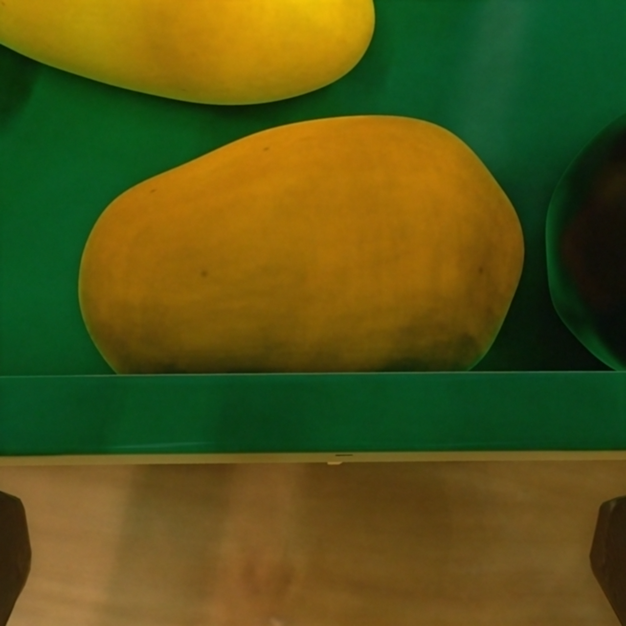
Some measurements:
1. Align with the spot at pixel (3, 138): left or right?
left
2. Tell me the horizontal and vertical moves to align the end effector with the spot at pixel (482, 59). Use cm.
right 4.5 centimeters, up 5.9 centimeters
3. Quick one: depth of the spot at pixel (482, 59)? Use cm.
18.3 centimeters
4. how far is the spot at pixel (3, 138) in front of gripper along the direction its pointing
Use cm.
9.6 centimeters
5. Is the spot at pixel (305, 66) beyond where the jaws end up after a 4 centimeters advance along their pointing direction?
yep
